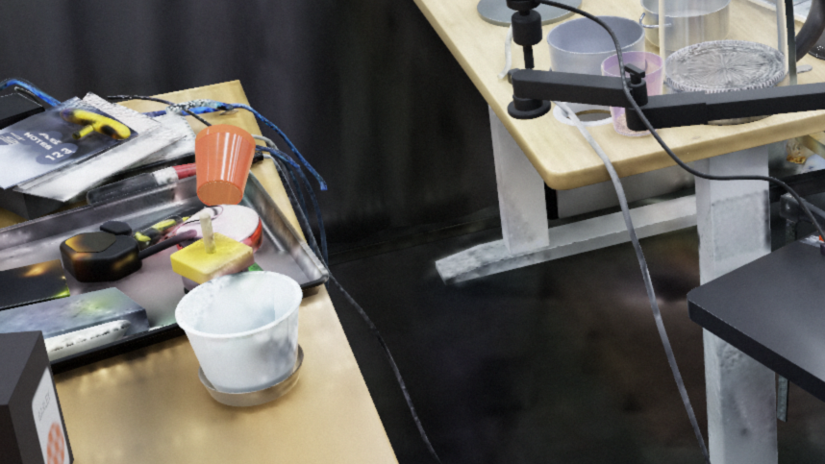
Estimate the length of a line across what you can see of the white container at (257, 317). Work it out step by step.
True size ≈ 11.1 cm
Opposite edges: (185, 331), (297, 331)
Size in pixels = 297 − 185 = 112 px
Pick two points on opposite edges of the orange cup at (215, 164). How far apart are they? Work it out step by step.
True size ≈ 6.6 cm
Opposite edges: (196, 164), (250, 164)
Size in pixels = 250 − 196 = 54 px
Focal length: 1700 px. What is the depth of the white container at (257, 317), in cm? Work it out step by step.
Depth = focal length × true size ÷ size in pixels = 1700 × 11.1 ÷ 112 = 168.5 cm
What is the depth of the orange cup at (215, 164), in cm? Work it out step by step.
Depth = focal length × true size ÷ size in pixels = 1700 × 6.6 ÷ 54 = 207.8 cm
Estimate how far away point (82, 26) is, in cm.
302.8
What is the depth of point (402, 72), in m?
3.277
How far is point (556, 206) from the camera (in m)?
3.453
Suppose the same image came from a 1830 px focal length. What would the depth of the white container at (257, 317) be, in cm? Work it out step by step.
Depth = focal length × true size ÷ size in pixels = 1830 × 11.1 ÷ 112 = 181.4 cm
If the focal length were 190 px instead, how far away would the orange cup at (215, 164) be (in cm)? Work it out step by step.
Depth = focal length × true size ÷ size in pixels = 190 × 6.6 ÷ 54 = 23.2 cm
